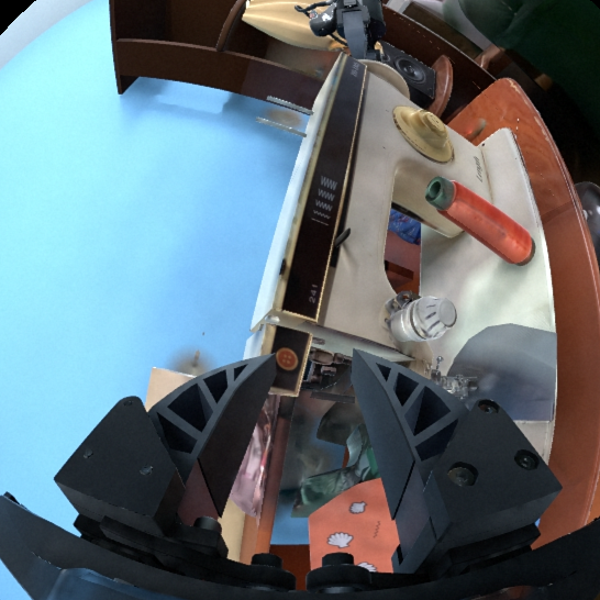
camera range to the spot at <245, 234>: 668 mm
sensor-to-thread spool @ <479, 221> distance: 175 mm
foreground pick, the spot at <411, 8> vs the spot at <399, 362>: the spot at <399, 362>
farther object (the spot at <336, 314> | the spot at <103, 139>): the spot at <103, 139>
